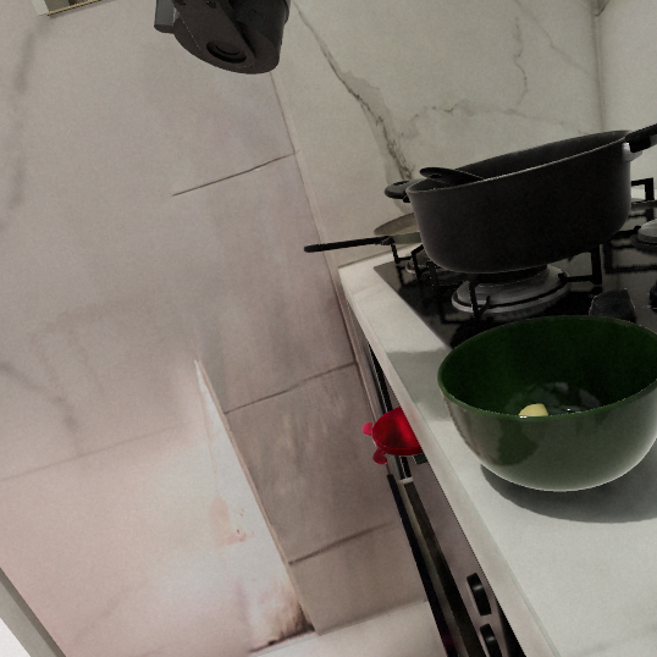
[request] Does the camera see the hob grate at (566,279) at a greater distance than the black cooking pot at (542,187)?
a. No b. Yes
[reply] b.
[request] Who is nearer to the camera, the spot at (109,489) or the spot at (257,649)?
a. the spot at (109,489) b. the spot at (257,649)
[reply] a.
[request] From this vantage point, how far off is the spot at (208,330)?
a. 46 centimetres b. 220 centimetres c. 101 centimetres d. 481 centimetres
[reply] c.
